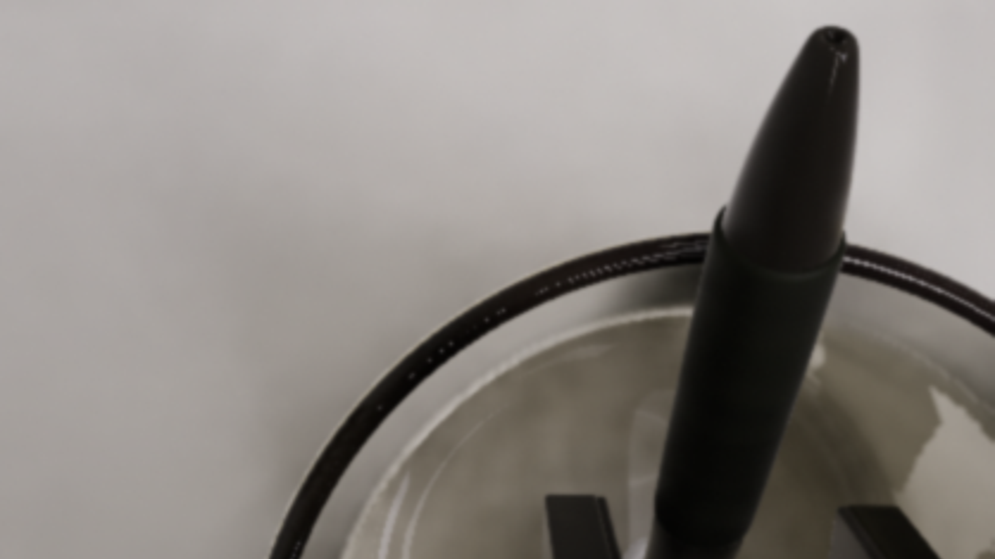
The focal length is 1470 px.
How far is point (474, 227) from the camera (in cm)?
22.6
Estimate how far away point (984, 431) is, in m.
0.155
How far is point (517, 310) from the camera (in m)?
0.140
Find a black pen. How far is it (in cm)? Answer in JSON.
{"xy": [772, 324], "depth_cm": 13.0}
